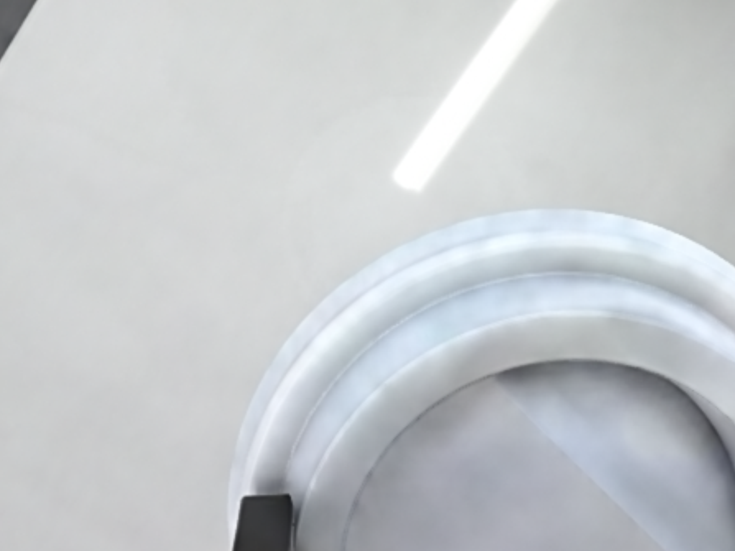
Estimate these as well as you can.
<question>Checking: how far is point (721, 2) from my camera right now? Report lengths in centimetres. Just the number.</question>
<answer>27.4</answer>
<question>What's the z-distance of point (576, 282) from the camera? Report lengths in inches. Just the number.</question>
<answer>5.8</answer>
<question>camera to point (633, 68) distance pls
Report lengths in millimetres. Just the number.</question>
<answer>276</answer>
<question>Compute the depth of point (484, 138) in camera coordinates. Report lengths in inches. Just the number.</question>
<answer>11.0</answer>
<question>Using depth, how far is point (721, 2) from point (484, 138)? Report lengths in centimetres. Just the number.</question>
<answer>6.5</answer>
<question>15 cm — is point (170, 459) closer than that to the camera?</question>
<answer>No.</answer>
